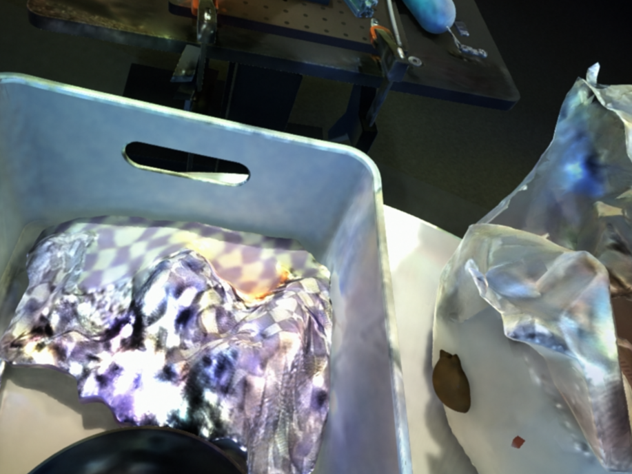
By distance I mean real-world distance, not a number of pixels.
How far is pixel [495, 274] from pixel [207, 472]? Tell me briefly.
Somewhere around 236 mm.

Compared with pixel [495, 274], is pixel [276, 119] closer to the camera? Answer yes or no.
no

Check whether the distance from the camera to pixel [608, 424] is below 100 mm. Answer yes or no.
no

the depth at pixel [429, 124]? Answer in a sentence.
It's 1979 mm away.

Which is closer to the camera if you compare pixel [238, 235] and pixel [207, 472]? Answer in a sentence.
That would be pixel [207, 472].

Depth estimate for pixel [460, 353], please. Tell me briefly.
Approximately 414 mm.

